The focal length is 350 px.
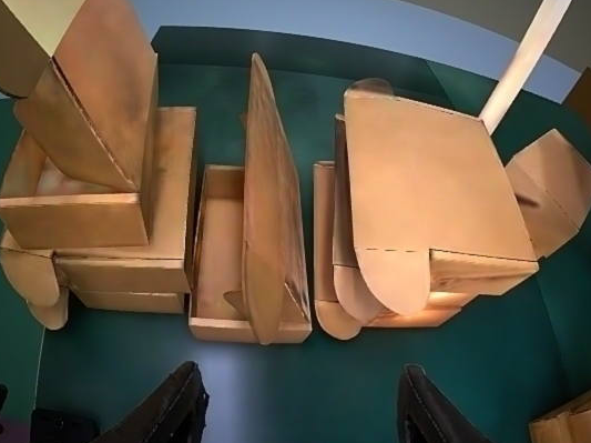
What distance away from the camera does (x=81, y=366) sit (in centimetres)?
29.1

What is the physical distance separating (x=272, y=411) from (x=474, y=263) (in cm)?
23.0

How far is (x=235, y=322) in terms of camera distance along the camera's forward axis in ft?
0.976

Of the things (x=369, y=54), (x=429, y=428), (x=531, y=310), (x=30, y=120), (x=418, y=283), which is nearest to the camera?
(x=429, y=428)

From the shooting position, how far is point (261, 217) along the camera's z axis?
0.204 meters

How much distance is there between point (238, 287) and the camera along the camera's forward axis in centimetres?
37.3

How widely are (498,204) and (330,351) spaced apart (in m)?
0.223

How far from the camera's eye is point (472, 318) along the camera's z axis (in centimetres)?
40.0

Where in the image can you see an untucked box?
(465, 203)

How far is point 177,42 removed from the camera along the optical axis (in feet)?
2.168

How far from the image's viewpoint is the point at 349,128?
0.305 m

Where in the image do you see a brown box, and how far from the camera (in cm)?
(265,299), 18.9 cm

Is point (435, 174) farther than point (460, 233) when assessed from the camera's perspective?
Yes

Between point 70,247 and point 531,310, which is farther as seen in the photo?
point 531,310

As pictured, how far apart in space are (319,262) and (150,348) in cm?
19.7

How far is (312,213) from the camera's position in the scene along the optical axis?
0.453 m

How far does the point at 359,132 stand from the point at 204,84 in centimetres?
39.3

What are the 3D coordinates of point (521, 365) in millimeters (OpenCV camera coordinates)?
(298, 193, 367)

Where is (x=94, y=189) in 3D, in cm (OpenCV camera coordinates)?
(-17.2, -2.7, 26.5)

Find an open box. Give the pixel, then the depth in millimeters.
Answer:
(84, 109), 150 millimeters
